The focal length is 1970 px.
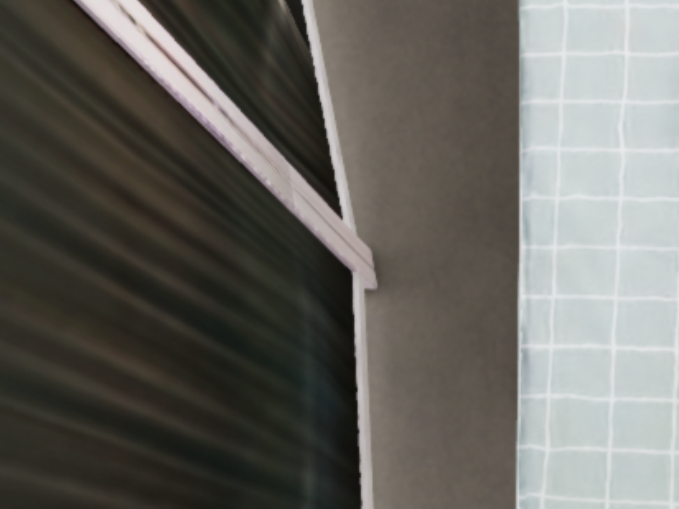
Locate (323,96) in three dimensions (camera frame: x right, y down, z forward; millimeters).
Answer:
(-18, -181, 2262)

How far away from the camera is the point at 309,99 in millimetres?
2174

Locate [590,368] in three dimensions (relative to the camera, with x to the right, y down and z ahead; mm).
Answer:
(191, 87, 1492)

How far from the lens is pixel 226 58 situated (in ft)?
6.028

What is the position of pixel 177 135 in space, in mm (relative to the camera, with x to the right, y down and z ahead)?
(-128, -94, 1564)

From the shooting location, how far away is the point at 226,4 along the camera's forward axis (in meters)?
1.846

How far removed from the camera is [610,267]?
1.504 metres

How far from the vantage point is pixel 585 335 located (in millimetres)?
1498

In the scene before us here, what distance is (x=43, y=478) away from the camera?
1.227m

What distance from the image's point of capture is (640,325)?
58.66 inches

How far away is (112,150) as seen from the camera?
137.3 cm

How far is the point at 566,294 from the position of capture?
150.8 cm
